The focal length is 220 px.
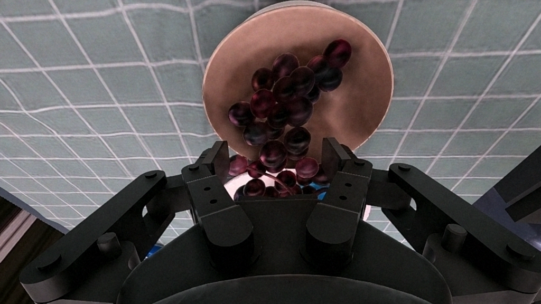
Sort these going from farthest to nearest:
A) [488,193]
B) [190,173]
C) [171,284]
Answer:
1. [488,193]
2. [190,173]
3. [171,284]

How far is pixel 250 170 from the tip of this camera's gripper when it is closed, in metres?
0.031

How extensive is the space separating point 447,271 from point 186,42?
0.193 m

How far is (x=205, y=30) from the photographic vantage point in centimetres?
16.4

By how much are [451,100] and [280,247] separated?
220 millimetres

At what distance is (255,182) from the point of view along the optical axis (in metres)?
0.169

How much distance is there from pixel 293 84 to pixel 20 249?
41.37 inches

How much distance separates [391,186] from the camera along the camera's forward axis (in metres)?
0.102

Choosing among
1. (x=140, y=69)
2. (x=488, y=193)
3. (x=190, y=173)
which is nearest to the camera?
(x=190, y=173)

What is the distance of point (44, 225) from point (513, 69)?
1198 millimetres

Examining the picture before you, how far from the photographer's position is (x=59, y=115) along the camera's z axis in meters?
0.227

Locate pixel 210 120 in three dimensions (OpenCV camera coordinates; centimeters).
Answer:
(-4.1, -2.1, 15.1)

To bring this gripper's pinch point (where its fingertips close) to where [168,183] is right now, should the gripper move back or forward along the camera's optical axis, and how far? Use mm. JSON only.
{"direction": "back", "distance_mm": 47}

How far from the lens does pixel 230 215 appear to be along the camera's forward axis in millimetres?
65

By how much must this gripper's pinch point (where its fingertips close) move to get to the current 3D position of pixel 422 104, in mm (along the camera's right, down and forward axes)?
(134, -43, 50)

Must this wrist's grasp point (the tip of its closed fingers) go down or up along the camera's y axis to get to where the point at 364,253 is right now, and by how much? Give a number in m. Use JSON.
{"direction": "down", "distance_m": 0.027}

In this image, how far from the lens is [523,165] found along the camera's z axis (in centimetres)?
29.9

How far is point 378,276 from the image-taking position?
5.5 cm

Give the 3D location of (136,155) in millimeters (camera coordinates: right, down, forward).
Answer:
(-160, 4, 269)

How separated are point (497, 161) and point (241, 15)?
1.022 feet

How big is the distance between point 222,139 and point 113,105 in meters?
0.132

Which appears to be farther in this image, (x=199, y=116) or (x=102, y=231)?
(x=199, y=116)

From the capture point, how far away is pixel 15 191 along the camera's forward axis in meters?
0.338

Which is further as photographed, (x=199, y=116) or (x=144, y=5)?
(x=199, y=116)

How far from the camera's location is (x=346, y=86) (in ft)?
0.565

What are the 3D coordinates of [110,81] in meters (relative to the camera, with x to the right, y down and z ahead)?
(-0.141, -0.062, 0.197)
